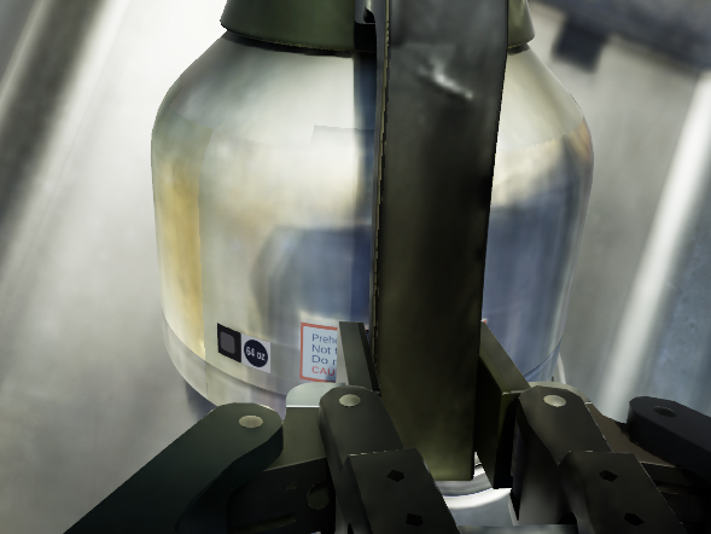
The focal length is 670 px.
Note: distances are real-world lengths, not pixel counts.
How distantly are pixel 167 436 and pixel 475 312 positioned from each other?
254 millimetres

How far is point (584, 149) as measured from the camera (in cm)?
21.9

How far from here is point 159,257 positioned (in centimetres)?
24.3

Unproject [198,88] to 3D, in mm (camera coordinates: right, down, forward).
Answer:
(-51, -58, 211)

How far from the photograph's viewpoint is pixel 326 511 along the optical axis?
125mm

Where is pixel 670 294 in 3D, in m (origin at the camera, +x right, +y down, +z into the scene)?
(0.173, 0.014, 0.381)

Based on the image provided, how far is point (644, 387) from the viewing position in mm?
381

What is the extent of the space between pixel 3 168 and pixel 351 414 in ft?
0.934

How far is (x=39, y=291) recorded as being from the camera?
1.140 ft

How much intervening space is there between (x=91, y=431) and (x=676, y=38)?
15.29 inches

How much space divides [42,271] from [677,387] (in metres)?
0.337

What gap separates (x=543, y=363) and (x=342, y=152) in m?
0.112

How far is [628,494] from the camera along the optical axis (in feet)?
0.322

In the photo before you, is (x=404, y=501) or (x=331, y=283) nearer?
(x=404, y=501)

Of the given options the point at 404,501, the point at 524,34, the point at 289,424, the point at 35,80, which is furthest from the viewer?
the point at 35,80

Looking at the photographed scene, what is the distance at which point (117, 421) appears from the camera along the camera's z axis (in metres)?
0.355

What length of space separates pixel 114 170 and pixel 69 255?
0.050 m

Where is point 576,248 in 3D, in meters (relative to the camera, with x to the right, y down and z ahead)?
(0.075, -0.007, 0.234)

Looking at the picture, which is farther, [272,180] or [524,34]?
[524,34]

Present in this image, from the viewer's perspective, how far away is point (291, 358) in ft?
0.687

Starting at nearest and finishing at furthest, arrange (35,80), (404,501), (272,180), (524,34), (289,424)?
(404,501) → (289,424) → (272,180) → (524,34) → (35,80)

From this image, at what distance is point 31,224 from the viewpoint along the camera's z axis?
34.5 cm

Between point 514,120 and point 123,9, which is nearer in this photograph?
point 514,120
